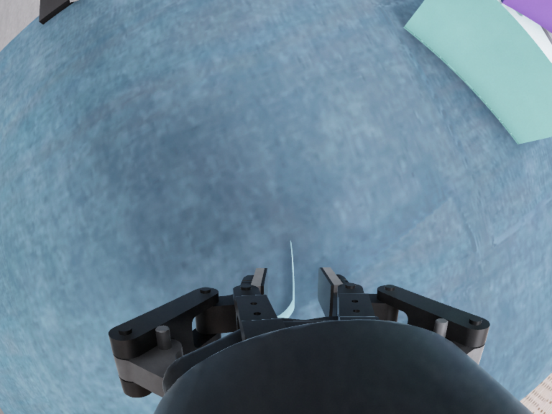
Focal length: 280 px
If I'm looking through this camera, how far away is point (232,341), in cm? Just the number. 8.2
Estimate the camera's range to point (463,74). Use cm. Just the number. 19.9
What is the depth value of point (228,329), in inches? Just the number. 4.8
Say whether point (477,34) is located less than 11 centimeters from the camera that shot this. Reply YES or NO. NO.
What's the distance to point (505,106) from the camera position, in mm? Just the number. 186
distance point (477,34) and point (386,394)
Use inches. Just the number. 9.6
